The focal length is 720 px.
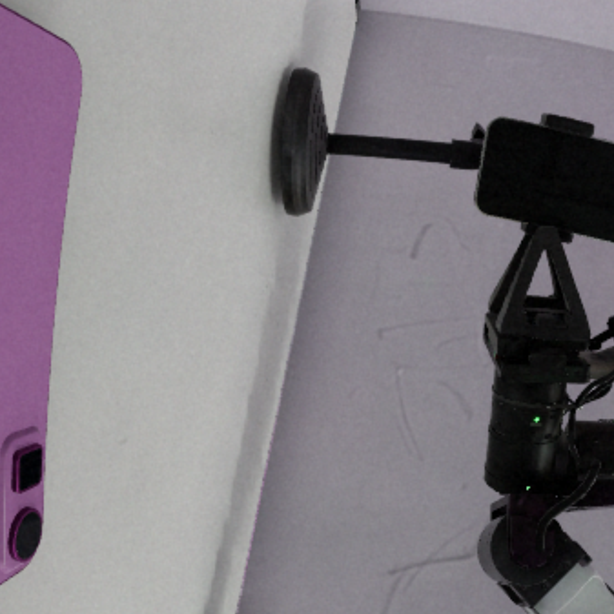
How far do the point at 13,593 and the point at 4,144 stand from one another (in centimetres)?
15.0

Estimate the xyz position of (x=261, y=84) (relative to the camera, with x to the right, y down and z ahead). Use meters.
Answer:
(-0.028, -0.143, 0.444)

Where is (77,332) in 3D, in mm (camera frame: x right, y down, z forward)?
(-82, 8, 246)

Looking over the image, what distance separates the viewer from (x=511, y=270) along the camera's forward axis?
518 millimetres

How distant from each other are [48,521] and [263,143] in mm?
307

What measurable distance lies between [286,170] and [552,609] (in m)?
0.368

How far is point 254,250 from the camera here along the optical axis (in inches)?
19.47

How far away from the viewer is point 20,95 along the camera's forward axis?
15.8 centimetres

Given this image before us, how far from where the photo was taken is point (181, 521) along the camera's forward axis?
1.343ft

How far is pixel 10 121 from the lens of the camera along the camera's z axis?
15.6cm

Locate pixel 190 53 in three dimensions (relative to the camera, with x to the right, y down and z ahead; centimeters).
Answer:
(-5.2, -11.7, 31.3)

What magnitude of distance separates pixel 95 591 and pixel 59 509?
6.5 centimetres

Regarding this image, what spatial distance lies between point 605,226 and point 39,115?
42.1 centimetres

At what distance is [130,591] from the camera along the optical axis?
333mm

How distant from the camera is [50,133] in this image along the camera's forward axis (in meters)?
0.174

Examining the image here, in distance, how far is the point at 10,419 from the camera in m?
0.172

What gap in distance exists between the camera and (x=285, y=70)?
50.1cm
